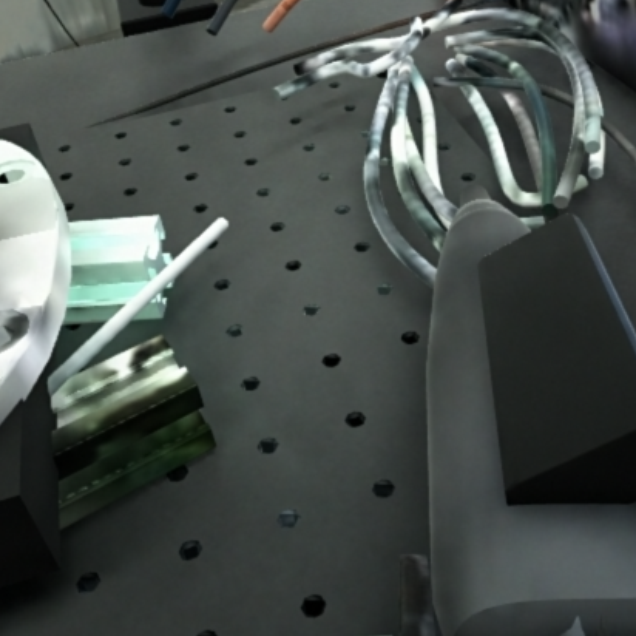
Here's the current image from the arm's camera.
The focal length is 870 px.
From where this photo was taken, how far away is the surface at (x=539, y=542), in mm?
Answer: 126 millimetres or so.
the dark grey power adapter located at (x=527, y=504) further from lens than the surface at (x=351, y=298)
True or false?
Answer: False
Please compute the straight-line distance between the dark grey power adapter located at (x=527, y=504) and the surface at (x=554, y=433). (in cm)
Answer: That's roughly 1.2 centimetres.
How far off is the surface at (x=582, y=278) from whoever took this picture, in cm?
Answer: About 17.3 centimetres from the camera.
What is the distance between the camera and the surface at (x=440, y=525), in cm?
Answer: It's about 13.9 centimetres away.
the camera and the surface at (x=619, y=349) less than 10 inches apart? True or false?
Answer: True
